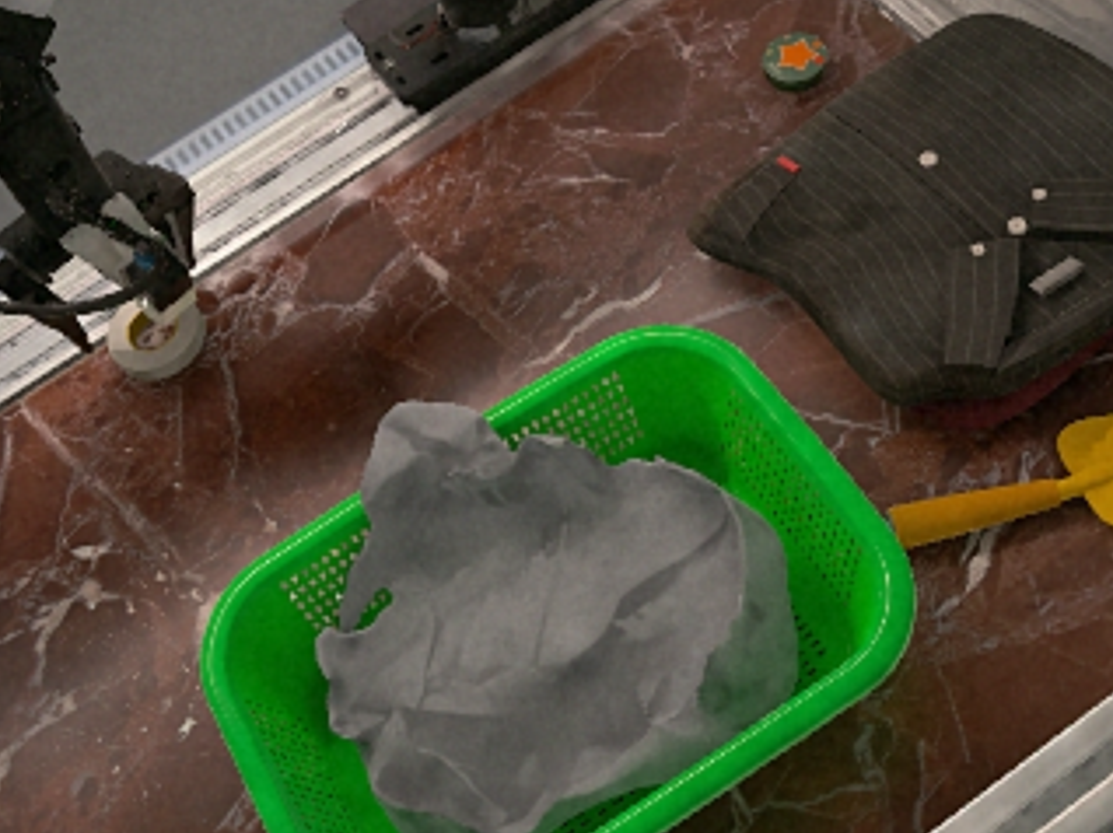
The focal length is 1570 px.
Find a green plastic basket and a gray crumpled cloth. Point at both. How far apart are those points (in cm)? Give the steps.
Green plastic basket: pixel (285, 694), depth ~ 97.1 cm
Gray crumpled cloth: pixel (484, 743), depth ~ 91.2 cm
Difference across the image ~ 12.5 cm
Depth difference = 97.1 - 91.2 = 5.9 cm
Total distance = sqrt(difference across the image**2 + depth difference**2) = sqrt(12.5**2 + 5.9**2) = 13.8 cm
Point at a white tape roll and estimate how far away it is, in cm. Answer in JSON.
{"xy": [148, 369], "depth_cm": 115.1}
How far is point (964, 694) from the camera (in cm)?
91.0
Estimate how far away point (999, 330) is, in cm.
95.2
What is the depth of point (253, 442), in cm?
111.4
